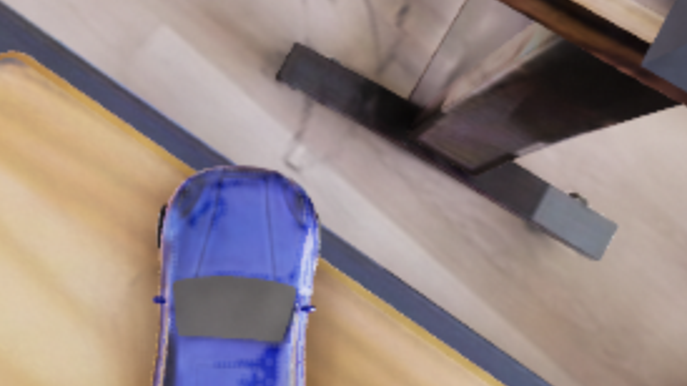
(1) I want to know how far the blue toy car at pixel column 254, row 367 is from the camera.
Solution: 107 mm, roughly.
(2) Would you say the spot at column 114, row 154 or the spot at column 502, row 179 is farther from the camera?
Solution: The spot at column 502, row 179 is deeper.
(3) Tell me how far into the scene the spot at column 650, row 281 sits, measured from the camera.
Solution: 1174 mm or so.
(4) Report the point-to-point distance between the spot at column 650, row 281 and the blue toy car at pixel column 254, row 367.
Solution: Around 1205 mm, point to point.
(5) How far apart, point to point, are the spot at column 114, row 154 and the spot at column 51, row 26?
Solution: 1061 mm
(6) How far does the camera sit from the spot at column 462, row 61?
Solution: The depth is 1062 mm.
